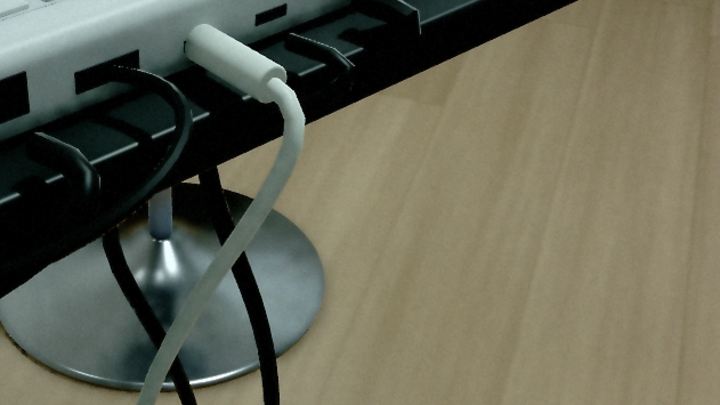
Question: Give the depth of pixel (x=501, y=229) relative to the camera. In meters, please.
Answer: 1.61 m

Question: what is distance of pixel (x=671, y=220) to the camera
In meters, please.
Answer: 1.66 m

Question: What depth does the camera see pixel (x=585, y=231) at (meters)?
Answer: 1.62 m

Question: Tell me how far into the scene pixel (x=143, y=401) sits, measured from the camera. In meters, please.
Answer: 0.28 m

